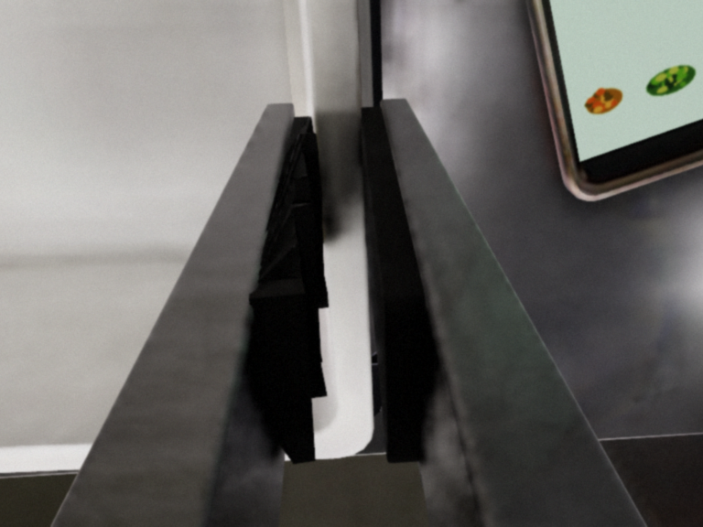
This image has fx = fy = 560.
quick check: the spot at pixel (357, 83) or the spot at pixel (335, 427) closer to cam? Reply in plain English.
The spot at pixel (357, 83) is closer.
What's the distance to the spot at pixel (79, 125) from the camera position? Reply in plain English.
The spot at pixel (79, 125) sits about 143 mm away.
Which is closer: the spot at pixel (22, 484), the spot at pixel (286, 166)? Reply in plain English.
The spot at pixel (286, 166) is closer to the camera.
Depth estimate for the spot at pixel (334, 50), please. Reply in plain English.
Roughly 72 mm from the viewpoint.
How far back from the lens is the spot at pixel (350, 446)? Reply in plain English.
103 mm or so.
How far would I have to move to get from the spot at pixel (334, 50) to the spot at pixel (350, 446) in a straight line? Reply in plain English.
roughly 68 mm
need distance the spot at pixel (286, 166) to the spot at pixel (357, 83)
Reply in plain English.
Around 20 mm, point to point.
